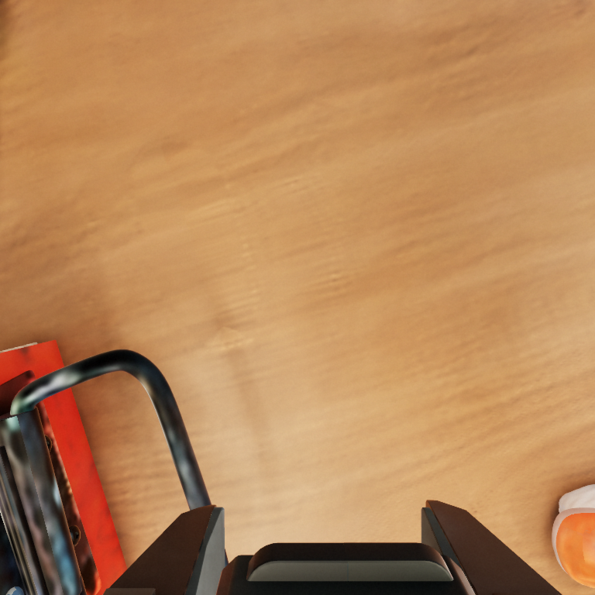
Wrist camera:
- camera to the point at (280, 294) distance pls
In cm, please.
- It's 18cm away.
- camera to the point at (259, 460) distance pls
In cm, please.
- It's 19cm away.
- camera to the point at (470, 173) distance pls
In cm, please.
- It's 17cm away.
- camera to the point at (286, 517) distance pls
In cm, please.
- It's 19cm away.
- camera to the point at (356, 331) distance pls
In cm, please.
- It's 18cm away.
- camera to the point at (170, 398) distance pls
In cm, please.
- It's 15cm away.
